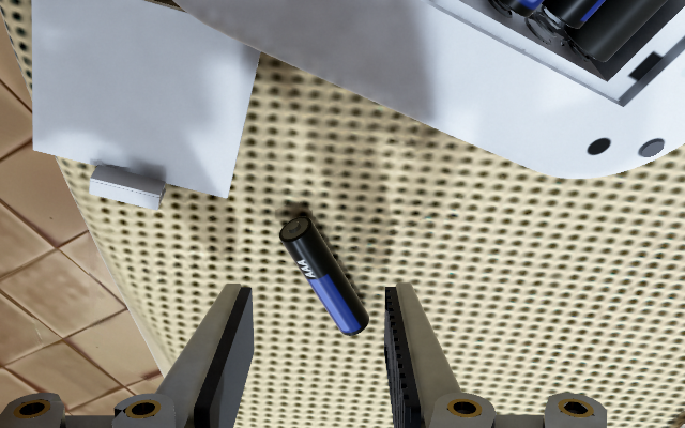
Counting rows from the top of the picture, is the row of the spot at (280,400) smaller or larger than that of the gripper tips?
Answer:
larger
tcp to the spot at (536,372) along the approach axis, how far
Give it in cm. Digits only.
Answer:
3.7
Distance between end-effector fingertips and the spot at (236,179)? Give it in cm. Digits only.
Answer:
4.6
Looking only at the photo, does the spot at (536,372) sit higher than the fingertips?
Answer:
no
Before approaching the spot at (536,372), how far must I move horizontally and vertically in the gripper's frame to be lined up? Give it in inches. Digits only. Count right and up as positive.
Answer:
[2.9, -1.5]
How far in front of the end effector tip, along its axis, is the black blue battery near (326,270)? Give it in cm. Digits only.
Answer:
0.9
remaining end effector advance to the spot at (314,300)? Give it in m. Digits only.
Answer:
0.028
